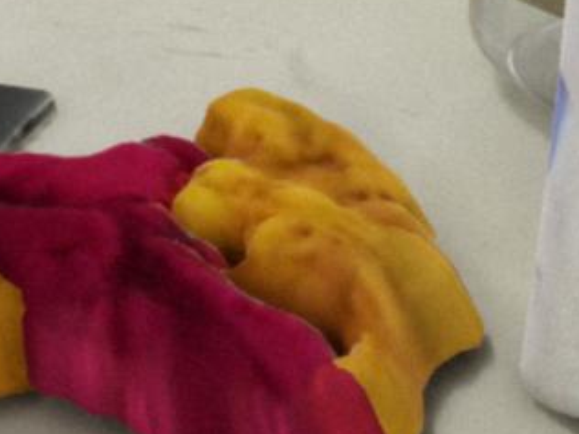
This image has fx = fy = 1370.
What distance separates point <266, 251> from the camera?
about 13.1 inches
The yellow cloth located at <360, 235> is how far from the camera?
about 13.3 inches
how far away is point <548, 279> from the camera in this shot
about 11.9 inches
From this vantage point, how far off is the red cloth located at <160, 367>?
about 11.9 inches
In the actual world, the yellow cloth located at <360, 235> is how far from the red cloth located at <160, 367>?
about 2.5 inches
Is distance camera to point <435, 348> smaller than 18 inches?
yes
